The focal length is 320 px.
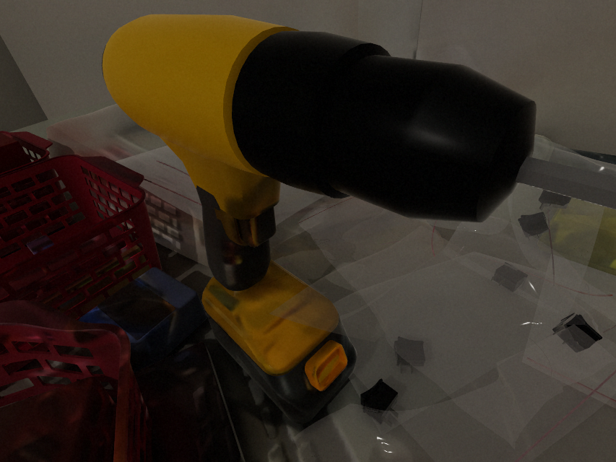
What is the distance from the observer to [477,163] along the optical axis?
0.060 m

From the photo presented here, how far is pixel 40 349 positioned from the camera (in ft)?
0.827

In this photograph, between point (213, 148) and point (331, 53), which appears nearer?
point (331, 53)

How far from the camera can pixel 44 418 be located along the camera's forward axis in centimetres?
15.7

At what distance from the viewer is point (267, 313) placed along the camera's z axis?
20.4cm

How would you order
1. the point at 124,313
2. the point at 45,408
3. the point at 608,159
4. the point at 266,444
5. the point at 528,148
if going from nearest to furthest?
the point at 528,148 < the point at 45,408 < the point at 266,444 < the point at 124,313 < the point at 608,159

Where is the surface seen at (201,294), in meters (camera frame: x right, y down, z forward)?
(-0.097, 0.058, 0.295)

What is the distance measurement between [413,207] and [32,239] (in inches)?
18.20

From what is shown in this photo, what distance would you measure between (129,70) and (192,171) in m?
0.049

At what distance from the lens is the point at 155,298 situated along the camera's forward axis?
0.251 m

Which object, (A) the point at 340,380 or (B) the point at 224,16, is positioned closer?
(B) the point at 224,16

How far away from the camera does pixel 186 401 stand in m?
0.201

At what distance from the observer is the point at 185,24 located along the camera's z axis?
0.368 ft

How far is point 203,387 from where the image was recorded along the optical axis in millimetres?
207

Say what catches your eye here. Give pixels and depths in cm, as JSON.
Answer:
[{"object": "red basket", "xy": [34, 315], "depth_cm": 17.7}]

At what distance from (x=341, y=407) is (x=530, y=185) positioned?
0.191 m

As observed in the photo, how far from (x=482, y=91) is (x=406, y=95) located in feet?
0.045

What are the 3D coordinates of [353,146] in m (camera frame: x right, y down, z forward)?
(0.010, -0.019, 0.073)
